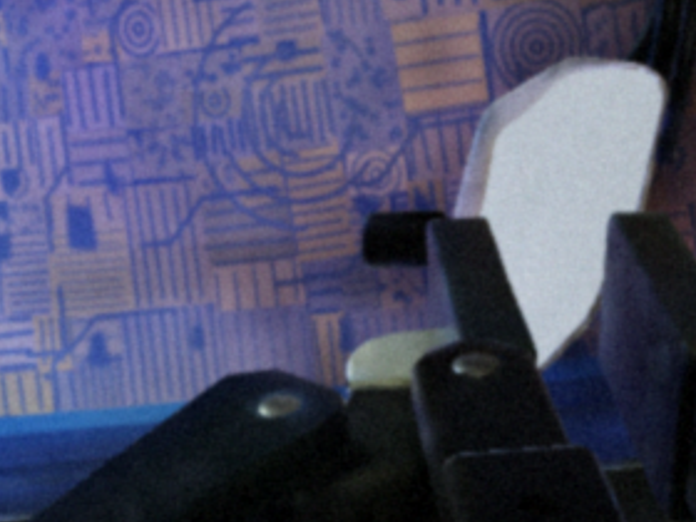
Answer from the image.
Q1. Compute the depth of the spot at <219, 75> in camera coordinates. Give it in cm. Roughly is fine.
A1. approx. 27 cm

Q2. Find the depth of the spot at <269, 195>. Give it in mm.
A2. approx. 270 mm

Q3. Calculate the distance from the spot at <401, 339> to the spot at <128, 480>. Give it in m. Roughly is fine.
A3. approx. 0.04 m

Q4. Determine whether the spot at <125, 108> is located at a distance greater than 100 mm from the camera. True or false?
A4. true

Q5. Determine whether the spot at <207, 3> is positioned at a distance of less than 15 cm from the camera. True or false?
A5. false

